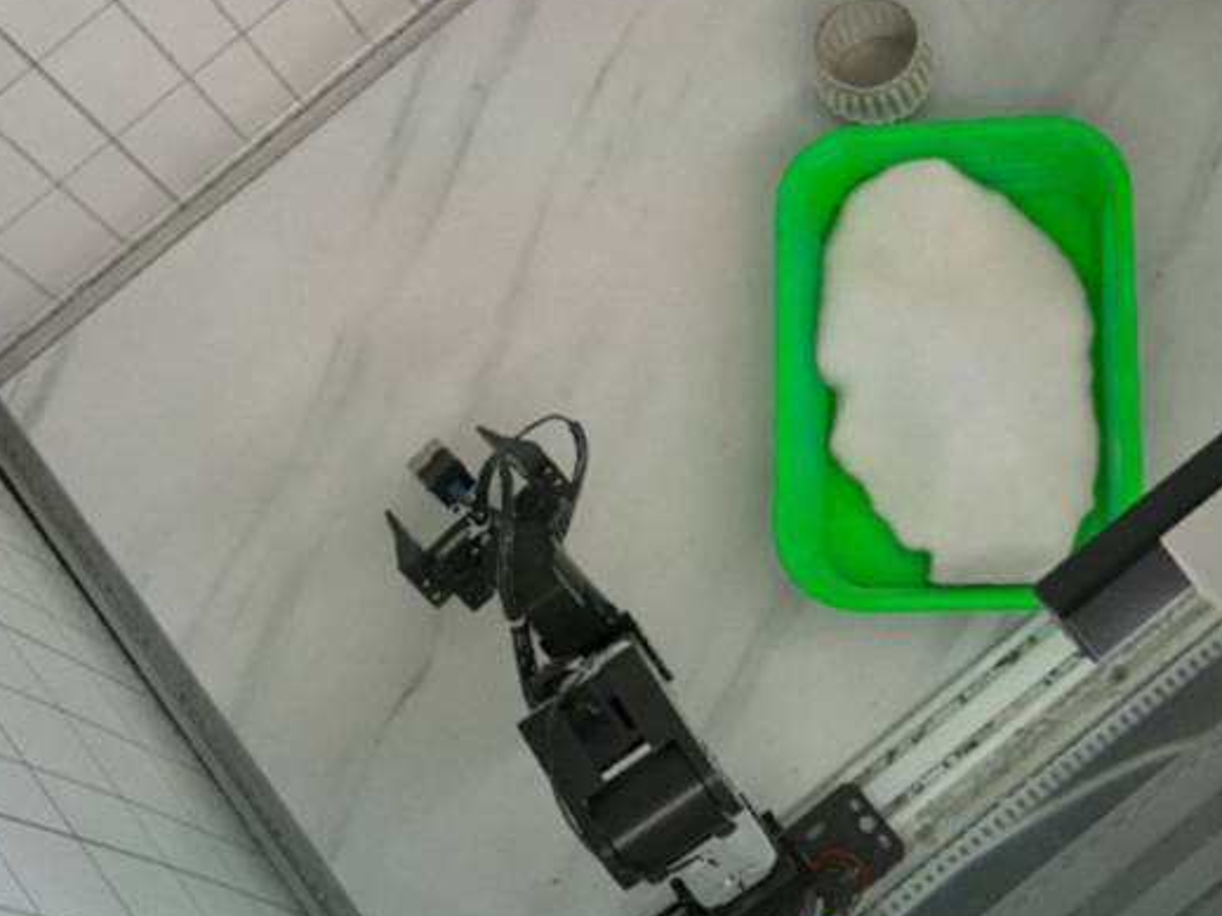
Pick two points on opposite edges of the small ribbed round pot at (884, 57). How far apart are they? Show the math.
Actual size ≈ 9.6 cm
Opposite edges: (812, 60), (934, 60)
Size in pixels = 934 - 812 = 122 px
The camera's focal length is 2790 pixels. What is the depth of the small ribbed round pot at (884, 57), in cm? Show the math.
Depth = focal length * actual size / size in pixels = 2790 * 9.6 / 122 = 219.5 cm
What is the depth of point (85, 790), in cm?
187.7
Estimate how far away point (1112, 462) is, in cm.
205.6
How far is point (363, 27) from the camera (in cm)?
236.7
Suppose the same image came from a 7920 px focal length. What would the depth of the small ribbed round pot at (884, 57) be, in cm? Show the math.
Depth = focal length * actual size / size in pixels = 7920 * 9.6 / 122 = 623.2 cm
